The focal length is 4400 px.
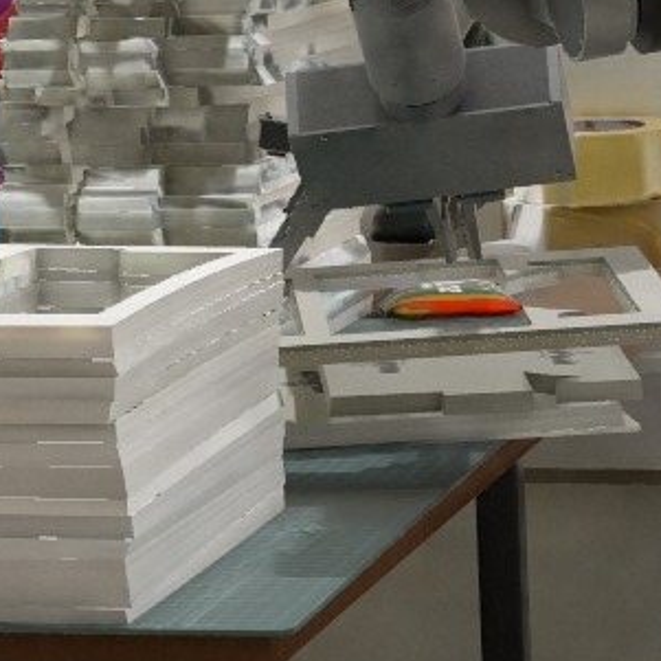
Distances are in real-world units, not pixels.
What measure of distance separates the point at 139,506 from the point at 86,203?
2.380 feet

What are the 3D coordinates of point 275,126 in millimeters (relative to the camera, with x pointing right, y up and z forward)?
(-33, 123, 2662)

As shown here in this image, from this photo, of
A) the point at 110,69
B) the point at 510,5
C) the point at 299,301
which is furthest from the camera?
the point at 110,69

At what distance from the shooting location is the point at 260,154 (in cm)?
277.5

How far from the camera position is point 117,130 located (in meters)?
2.77

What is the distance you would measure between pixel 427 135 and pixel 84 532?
370 millimetres

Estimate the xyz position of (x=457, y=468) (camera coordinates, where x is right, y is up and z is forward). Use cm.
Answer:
(6.9, -7.5, 239.8)

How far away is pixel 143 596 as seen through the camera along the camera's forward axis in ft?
6.80

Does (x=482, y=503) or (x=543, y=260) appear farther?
(x=482, y=503)

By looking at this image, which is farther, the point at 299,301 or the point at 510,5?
the point at 299,301

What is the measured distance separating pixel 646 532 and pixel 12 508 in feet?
4.04

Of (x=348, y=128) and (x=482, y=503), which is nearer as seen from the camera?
(x=348, y=128)

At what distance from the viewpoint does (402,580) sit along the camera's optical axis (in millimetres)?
3282

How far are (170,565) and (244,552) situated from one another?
9.6 cm

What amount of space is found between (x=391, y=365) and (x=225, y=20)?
0.29 meters

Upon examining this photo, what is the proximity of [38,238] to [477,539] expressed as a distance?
0.52m

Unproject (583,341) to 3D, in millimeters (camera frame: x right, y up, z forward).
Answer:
(141, -6, 2449)

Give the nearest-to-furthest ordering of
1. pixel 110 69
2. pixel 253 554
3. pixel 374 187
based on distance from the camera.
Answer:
pixel 253 554 < pixel 374 187 < pixel 110 69

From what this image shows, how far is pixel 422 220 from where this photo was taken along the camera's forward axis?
10.175 ft

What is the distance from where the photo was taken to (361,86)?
2328mm

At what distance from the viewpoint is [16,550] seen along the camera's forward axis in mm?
2062

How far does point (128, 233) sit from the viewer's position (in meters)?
2.75

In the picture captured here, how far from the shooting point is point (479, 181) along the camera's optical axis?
236.0 centimetres
